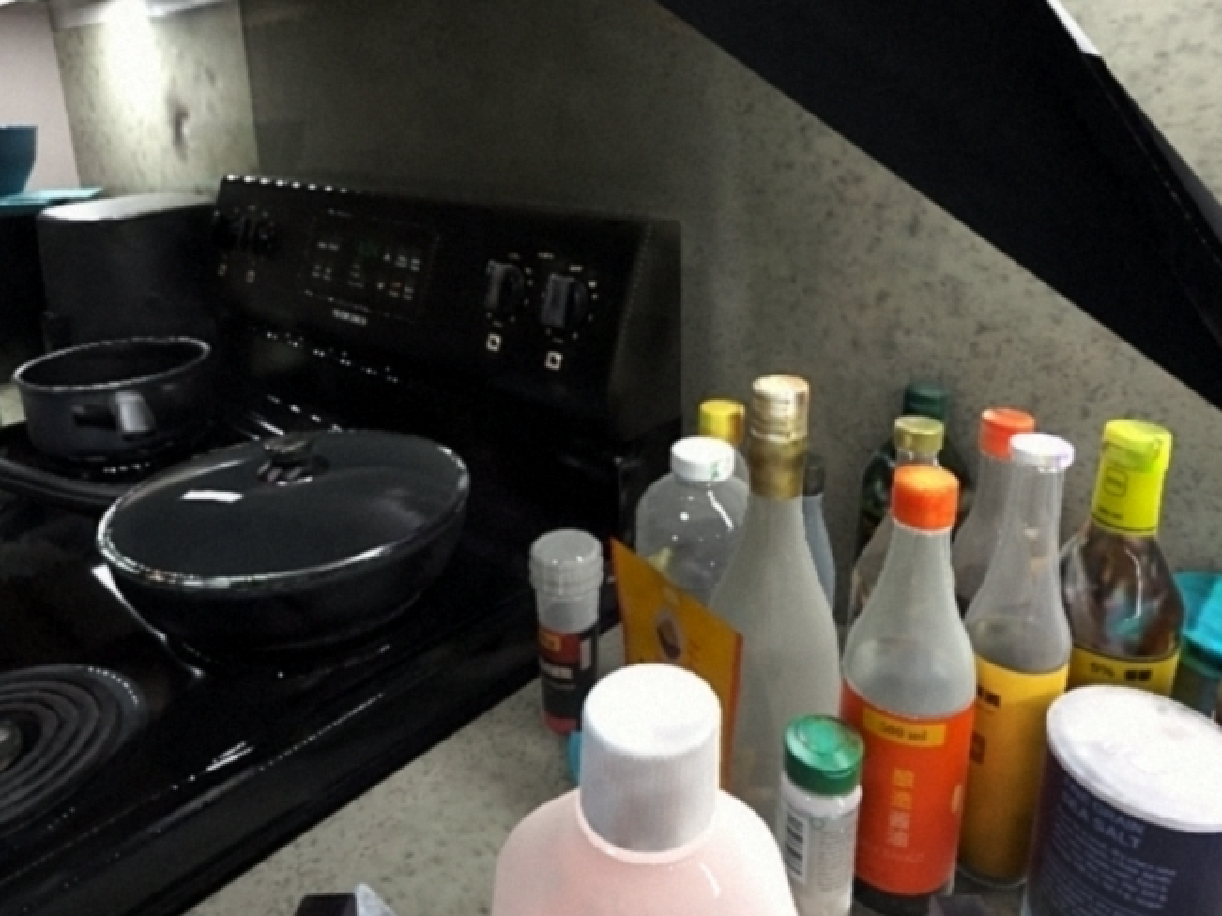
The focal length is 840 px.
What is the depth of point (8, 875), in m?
0.432
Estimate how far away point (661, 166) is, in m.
0.743
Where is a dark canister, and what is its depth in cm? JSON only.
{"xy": [1162, 821], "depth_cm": 35.7}
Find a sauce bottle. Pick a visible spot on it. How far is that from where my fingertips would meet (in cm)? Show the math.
Where the fingertips would meet: pixel (640, 893), depth: about 13.9 cm
Sauce bottle: pixel (920, 757), depth: about 42.7 cm
Ahead = object depth - fingertip depth = 42.7 - 13.9 = 28.8 cm
Right of the fingertips: about 14.6 cm
Down from the fingertips: about 12.0 cm
Straight-line distance = sqrt(ahead^2 + right^2 + down^2) = sqrt(28.8^2 + 14.6^2 + 12.0^2) = 34.4 cm
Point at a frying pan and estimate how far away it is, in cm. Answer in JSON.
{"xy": [222, 612], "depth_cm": 55.2}
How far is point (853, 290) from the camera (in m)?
0.648
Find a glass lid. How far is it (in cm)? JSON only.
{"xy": [361, 498], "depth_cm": 63.2}
